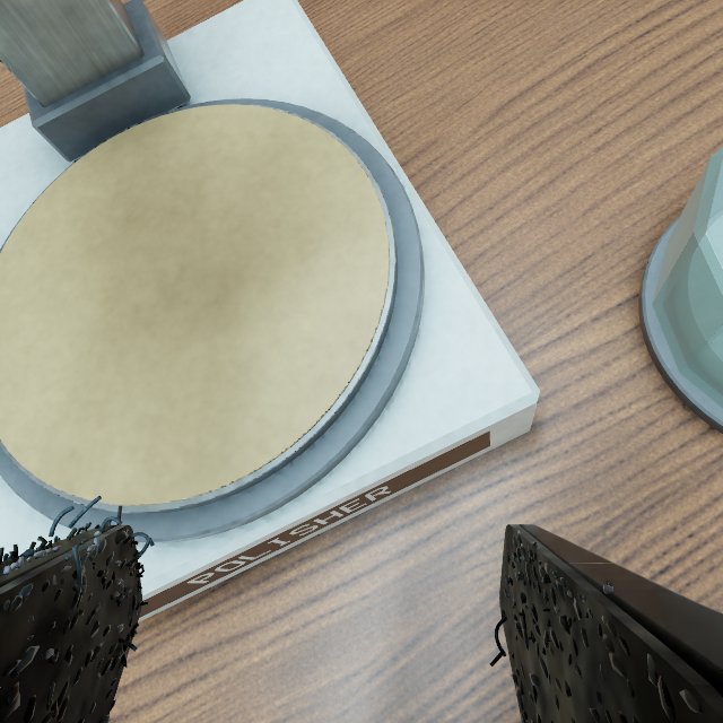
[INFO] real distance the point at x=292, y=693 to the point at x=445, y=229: 8.0 in
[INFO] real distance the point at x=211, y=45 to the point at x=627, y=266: 8.7 in
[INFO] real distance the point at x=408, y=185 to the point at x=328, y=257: 2.0 in
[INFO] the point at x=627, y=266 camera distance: 9.5 in
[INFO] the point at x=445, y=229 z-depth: 10.5 in
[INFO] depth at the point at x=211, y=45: 11.0 in
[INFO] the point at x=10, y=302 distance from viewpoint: 9.0 in
